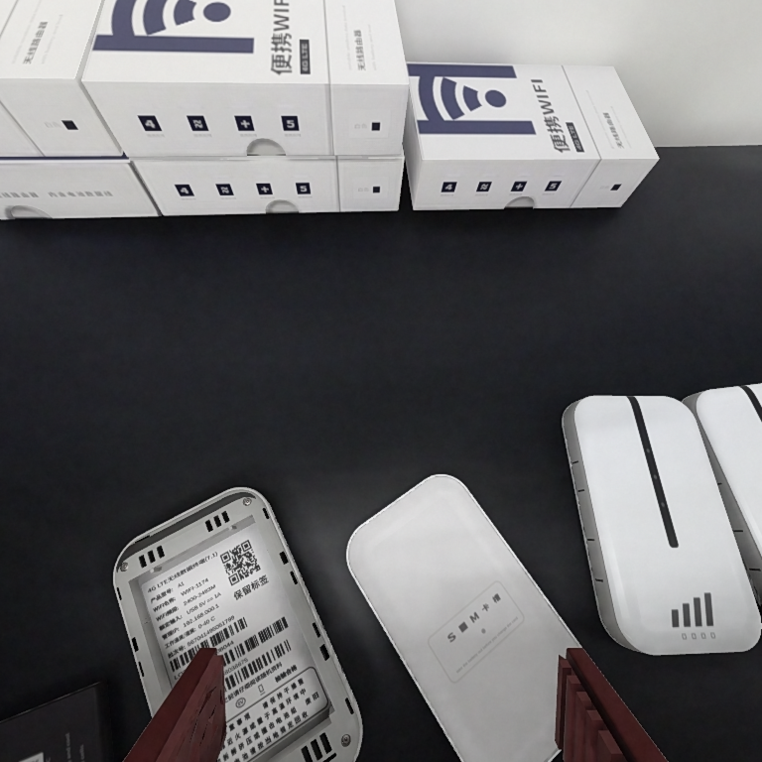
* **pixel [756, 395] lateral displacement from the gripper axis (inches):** 7.2 right
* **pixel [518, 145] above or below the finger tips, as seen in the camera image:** above
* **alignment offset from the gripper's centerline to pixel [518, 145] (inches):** 3.0 right / 7.6 up
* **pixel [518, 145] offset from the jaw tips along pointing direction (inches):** 5.7
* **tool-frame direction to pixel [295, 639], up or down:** down
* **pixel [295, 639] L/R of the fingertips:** left
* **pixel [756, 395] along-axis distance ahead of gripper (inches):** 4.2
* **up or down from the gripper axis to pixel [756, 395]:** up
